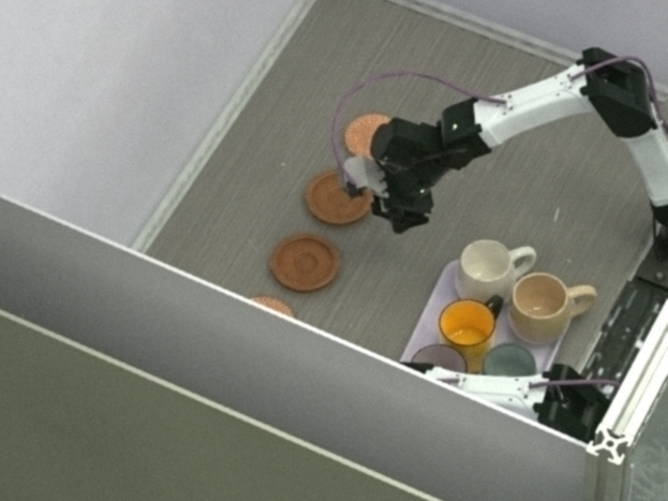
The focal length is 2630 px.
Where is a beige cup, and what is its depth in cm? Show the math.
Location: (551, 299)
Opposite edges: (539, 343), (558, 279)
Apparent size = sqrt((558 - 539)**2 + (343 - 279)**2) = 67 px
Physical size ~ 10.3 cm
Depth = focal length * physical size / apparent size = 2630 * 10.3 / 67 = 404.3 cm
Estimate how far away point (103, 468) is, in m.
3.246
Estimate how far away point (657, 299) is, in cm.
412.3
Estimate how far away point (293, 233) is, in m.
4.234
